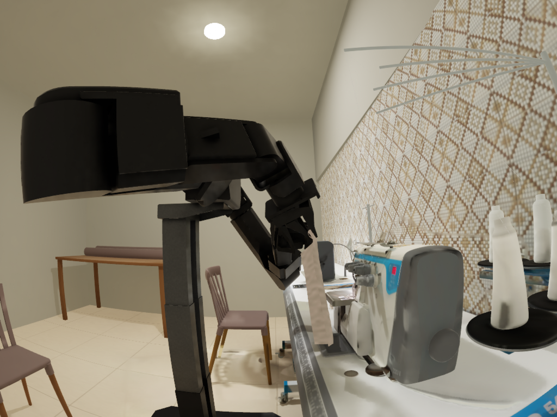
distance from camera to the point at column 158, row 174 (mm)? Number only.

253

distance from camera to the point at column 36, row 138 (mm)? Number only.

158

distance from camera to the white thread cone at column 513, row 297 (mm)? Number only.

196

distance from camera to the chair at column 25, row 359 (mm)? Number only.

683

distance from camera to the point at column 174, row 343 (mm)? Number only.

642

